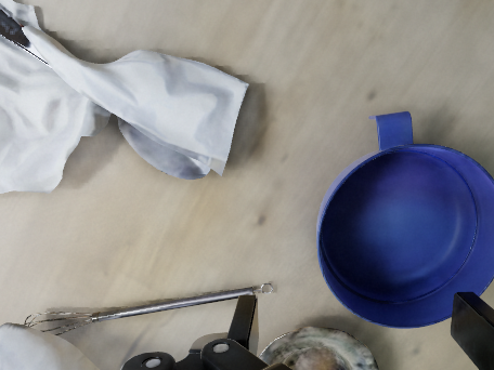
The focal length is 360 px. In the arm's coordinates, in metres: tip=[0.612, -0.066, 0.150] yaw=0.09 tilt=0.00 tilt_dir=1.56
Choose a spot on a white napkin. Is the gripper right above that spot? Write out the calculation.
White napkin: pixel (5, 140)
Going straight down, the gripper lands at: (331, 249)
Gap right in the image ≈ -0.201 m
Gap up in the image ≈ 0.071 m
Image right, in the arm's axes = (cos(yaw), sin(yaw)) = (cos(0.09), sin(0.09)) = (0.996, 0.090)
Image up, in the arm's axes = (-sin(yaw), cos(yaw)) = (-0.090, 0.996)
Move = gap right * image right + gap up * image up = -0.201 * (0.996, 0.090) + 0.071 * (-0.090, 0.996) = (-0.207, 0.053) m
Target = tip + move = (0.612, -0.066) + (-0.207, 0.053) = (0.405, -0.013) m
Distance to move = sqrt((-0.207)^2 + 0.053^2) = 0.214 m
Lined up (within 0.02 m)? 0.214 >= 0.02, so no
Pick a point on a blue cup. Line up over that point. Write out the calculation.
Blue cup: pixel (385, 224)
Going straight down, the gripper lands at: (331, 249)
Gap right in the image ≈ 0.036 m
Gap up in the image ≈ 0.017 m
Image right, in the arm's axes = (cos(yaw), sin(yaw)) = (cos(0.09), sin(0.09)) = (0.996, 0.090)
Image up, in the arm's axes = (-sin(yaw), cos(yaw)) = (-0.090, 0.996)
Move = gap right * image right + gap up * image up = 0.036 * (0.996, 0.090) + 0.017 * (-0.090, 0.996) = (0.034, 0.020) m
Target = tip + move = (0.612, -0.066) + (0.034, 0.020) = (0.646, -0.046) m
Distance to move = sqrt(0.034^2 + 0.020^2) = 0.039 m
Lined up to begin with (within 0.02 m)? 0.039 >= 0.02, so no
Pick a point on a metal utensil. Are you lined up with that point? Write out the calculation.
Metal utensil: pixel (202, 299)
Going straight down, the gripper lands at: (331, 249)
Gap right in the image ≈ -0.090 m
Gap up in the image ≈ -0.035 m
Image right, in the arm's axes = (cos(yaw), sin(yaw)) = (cos(0.09), sin(0.09)) = (0.996, 0.090)
Image up, in the arm's axes = (-sin(yaw), cos(yaw)) = (-0.090, 0.996)
Move = gap right * image right + gap up * image up = -0.090 * (0.996, 0.090) + (-0.035) * (-0.090, 0.996) = (-0.086, -0.043) m
Target = tip + move = (0.612, -0.066) + (-0.086, -0.043) = (0.526, -0.109) m
Distance to move = sqrt((-0.086)^2 + (-0.043)^2) = 0.096 m
Lined up (within 0.02 m)? 0.096 >= 0.02, so no
